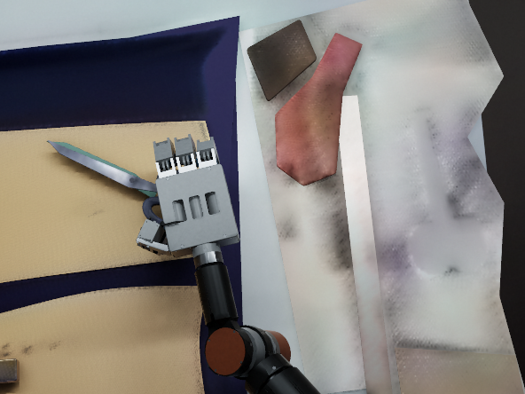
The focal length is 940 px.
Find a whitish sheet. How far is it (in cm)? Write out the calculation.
Location: (437, 73)
Opposite edges: (360, 1), (428, 349)
Size in the image = √((428 - 360)² + (349 - 1)²) = 355 px
Real size ≈ 60.9 cm
Depth = focal length × real size / size in the image = 940 × 60.9 / 355 = 161.3 cm
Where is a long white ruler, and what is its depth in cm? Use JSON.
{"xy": [360, 211], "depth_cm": 155.7}
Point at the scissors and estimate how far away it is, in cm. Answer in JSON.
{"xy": [129, 180], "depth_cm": 152.2}
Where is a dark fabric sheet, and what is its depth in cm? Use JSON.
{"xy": [17, 100], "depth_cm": 159.7}
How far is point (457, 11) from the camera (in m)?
1.671
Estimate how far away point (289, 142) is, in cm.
157.4
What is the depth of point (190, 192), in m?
1.368
